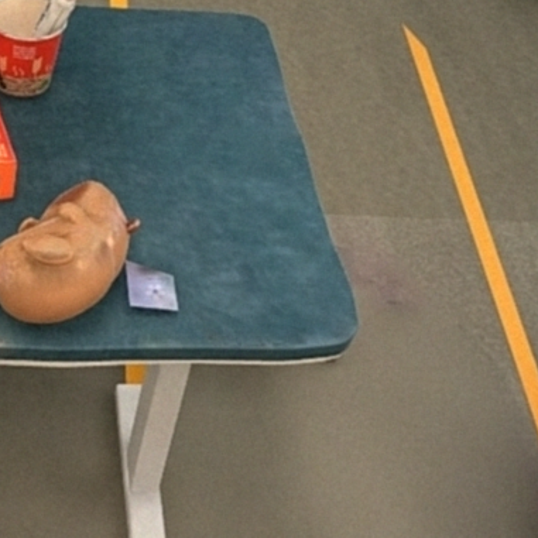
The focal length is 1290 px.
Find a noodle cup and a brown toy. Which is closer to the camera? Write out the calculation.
Noodle cup: pixel (6, 20), depth ≈ 186.3 cm
Brown toy: pixel (72, 273), depth ≈ 145.3 cm
Comparison: 145.3 < 186.3
Closer to the camera: brown toy
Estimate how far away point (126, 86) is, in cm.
190.5
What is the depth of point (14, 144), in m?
1.773
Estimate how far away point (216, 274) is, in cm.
164.0
